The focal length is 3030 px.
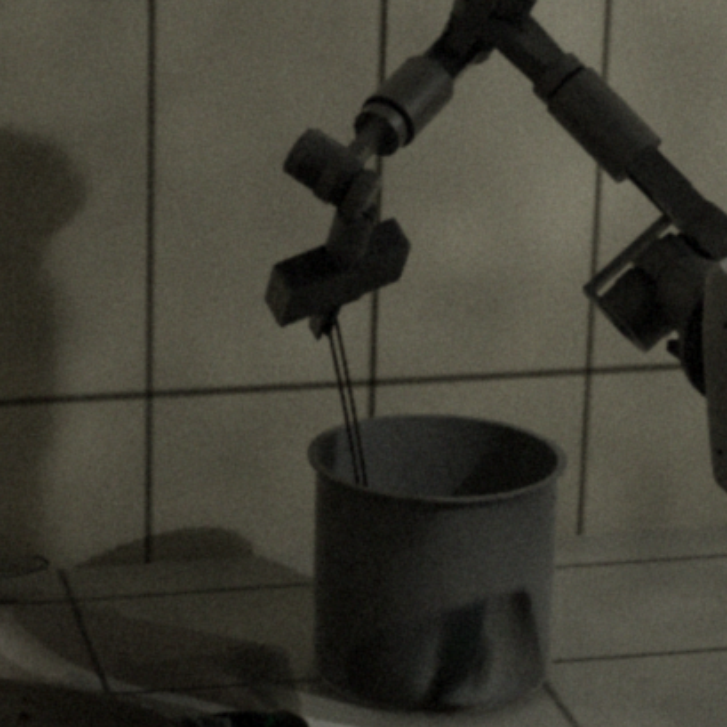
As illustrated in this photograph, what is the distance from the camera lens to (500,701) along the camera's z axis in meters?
3.81

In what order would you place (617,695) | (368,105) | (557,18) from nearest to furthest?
(368,105), (617,695), (557,18)

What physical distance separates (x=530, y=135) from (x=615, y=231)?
0.639 feet

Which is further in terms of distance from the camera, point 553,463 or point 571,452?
point 571,452

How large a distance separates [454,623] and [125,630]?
0.51m

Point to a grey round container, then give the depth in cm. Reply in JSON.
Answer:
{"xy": [423, 564], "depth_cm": 372.9}

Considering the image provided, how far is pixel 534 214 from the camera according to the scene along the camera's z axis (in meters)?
4.22

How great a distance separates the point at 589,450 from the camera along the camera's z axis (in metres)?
4.36

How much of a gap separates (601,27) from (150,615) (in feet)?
3.32

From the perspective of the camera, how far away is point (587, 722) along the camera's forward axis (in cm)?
379.1

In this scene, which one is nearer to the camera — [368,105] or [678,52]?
[368,105]

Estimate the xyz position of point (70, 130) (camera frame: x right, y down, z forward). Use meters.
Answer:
(-0.390, -0.309, 4.020)

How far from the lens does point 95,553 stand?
422.0 cm

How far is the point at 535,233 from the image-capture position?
4.23 metres

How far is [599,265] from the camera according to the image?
4270 millimetres

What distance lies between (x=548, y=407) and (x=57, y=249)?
2.465 ft

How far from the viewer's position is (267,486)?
13.948 ft

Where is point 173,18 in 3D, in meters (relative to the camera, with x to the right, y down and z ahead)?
(-0.252, -0.457, 4.006)
